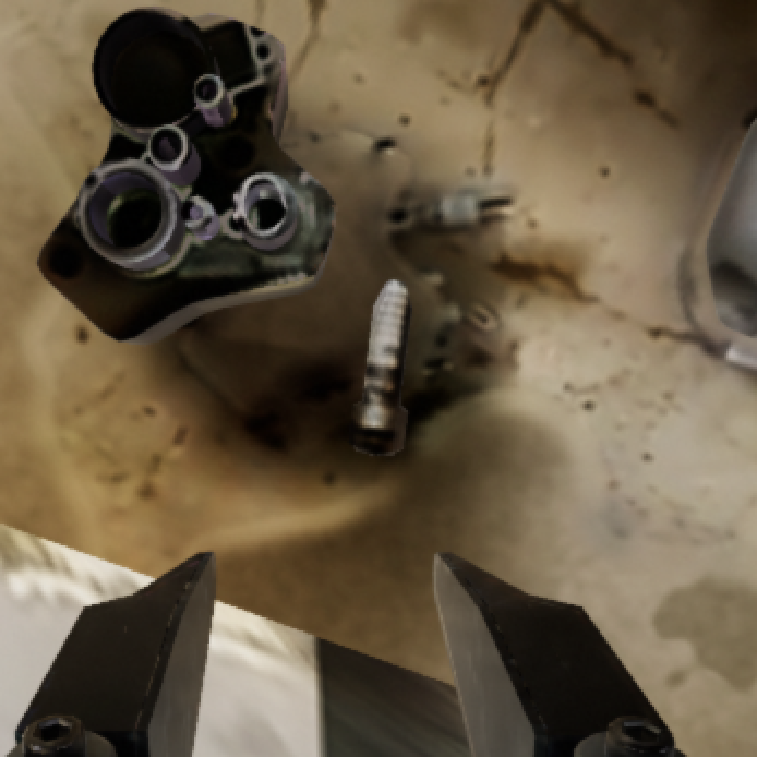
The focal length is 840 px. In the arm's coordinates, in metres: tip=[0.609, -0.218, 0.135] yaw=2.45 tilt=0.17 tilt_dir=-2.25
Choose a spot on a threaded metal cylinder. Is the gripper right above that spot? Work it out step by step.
Threaded metal cylinder: pixel (387, 358)
Where the gripper would land: (313, 458)
Gap right in the picture: about 0.022 m
Gap up in the picture: about 0.035 m
Picture right, in the arm's axes = (cos(yaw), sin(yaw)) = (cos(2.45), sin(2.45)) = (-0.770, 0.638)
Picture up, in the arm's axes = (-sin(yaw), cos(yaw)) = (-0.638, -0.770)
Move = gap right * picture right + gap up * picture up = 0.022 * (-0.770, 0.638) + 0.035 * (-0.638, -0.770) = (-0.039, -0.013) m
Goal = tip + move = (0.609, -0.218) + (-0.039, -0.013) = (0.570, -0.231) m
Distance to move = sqrt((-0.039)^2 + (-0.013)^2) = 0.041 m
Lined up (within 0.02 m)? 0.041 >= 0.02, so no
